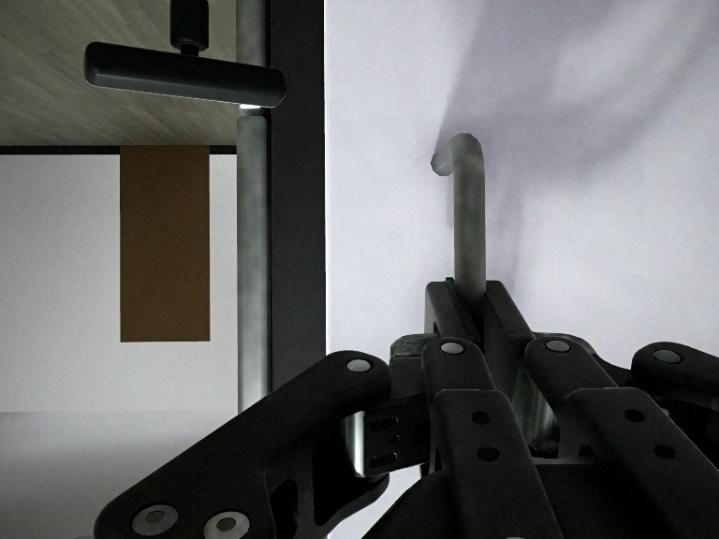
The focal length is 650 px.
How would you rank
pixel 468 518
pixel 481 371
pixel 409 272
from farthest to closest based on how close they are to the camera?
pixel 409 272 → pixel 481 371 → pixel 468 518

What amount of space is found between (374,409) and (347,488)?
1.8 centimetres

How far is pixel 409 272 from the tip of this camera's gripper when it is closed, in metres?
0.03

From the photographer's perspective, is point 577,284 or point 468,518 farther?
point 577,284

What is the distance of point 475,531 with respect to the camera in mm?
75

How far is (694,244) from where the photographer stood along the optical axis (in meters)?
0.20

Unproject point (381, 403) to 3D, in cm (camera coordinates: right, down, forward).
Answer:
(0.4, 2.4, 11.8)

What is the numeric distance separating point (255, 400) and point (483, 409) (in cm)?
102.9

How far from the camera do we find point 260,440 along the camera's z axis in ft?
0.33

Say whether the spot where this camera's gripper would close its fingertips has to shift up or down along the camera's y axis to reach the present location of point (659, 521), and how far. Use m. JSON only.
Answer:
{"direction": "down", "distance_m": 0.018}

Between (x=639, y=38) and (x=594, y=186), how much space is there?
4.8 centimetres

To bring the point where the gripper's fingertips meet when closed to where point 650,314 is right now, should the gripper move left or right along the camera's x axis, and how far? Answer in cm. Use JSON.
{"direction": "right", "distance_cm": 6.1}

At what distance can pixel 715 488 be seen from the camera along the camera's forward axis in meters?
0.08

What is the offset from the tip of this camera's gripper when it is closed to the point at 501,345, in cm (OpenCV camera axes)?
(0.4, 0.5, -3.0)

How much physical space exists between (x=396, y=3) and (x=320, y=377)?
125 millimetres

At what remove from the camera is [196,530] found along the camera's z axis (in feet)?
0.27

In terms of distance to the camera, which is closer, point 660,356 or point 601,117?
point 660,356

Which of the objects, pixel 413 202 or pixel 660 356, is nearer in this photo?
pixel 660 356

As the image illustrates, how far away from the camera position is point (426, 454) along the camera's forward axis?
0.410 feet

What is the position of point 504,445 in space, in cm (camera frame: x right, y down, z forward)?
(2.0, 2.4, 9.0)

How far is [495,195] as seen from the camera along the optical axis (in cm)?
19.3

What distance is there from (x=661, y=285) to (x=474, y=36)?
0.309 feet

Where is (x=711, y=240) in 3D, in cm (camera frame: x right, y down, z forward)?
(10.8, -0.9, 19.8)

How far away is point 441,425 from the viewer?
9.6 centimetres

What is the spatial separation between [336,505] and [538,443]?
0.04m

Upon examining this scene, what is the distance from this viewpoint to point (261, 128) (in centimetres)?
109.7

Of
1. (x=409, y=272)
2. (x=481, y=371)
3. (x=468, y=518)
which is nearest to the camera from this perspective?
(x=468, y=518)
